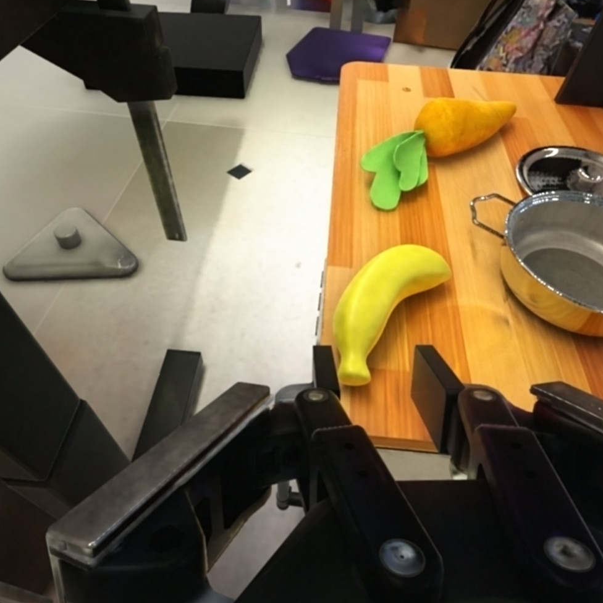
**Question:** Would you say the floor stand seen at (55, 257) sits under 200cm away from the camera? Reply YES or NO.
**Answer:** YES

**Question:** Would you say the yellow toy banana seen at (354, 330) sits under 10cm away from the camera? Reply YES or NO.
**Answer:** NO

**Question:** Would you say the toy carrot seen at (466, 121) sits under 18cm away from the camera? Reply YES or NO.
**Answer:** NO

**Question:** Would you say the purple flat panel seen at (317, 63) sits under 90cm away from the camera? Reply YES or NO.
**Answer:** NO

**Question:** Would you say point (433, 485) sits under 21cm away from the camera? Reply YES or NO.
**Answer:** YES

